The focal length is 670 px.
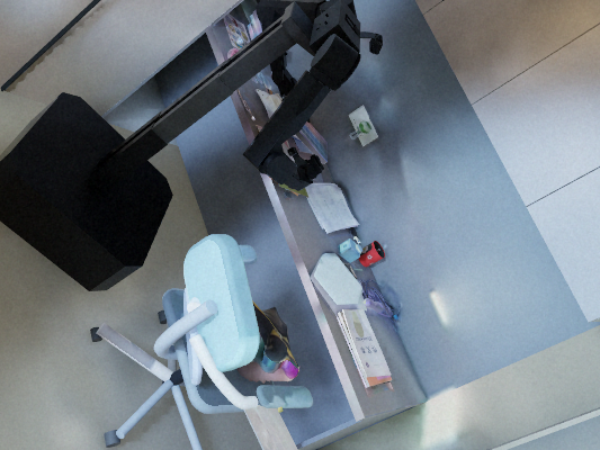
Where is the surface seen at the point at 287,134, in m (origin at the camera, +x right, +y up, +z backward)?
(-0.038, 0.279, -2.060)

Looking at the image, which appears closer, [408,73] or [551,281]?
[551,281]

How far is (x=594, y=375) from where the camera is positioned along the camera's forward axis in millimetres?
2370

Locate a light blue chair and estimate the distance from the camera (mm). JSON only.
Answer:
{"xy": [221, 287], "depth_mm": 2059}

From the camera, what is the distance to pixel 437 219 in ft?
9.12

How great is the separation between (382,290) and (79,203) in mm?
1283

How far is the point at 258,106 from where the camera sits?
2.82 metres

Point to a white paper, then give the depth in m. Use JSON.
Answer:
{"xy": [338, 288], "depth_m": 2.535}

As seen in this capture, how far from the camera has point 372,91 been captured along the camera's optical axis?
3.03 m

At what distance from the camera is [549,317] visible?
2484mm

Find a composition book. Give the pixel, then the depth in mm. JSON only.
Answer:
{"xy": [376, 361], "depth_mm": 2463}

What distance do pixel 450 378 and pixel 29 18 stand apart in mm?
2111

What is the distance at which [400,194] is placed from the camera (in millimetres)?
2888

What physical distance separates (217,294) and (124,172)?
2.304ft

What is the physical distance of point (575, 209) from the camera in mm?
2169

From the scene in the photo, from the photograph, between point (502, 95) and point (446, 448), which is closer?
point (502, 95)

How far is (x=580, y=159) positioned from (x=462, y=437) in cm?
116.5

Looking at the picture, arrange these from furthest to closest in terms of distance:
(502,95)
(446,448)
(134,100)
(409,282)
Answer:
(134,100) > (409,282) > (446,448) > (502,95)

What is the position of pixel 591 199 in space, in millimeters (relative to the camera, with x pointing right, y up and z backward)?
(946, 82, -2146)

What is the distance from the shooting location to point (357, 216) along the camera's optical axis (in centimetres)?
298.9
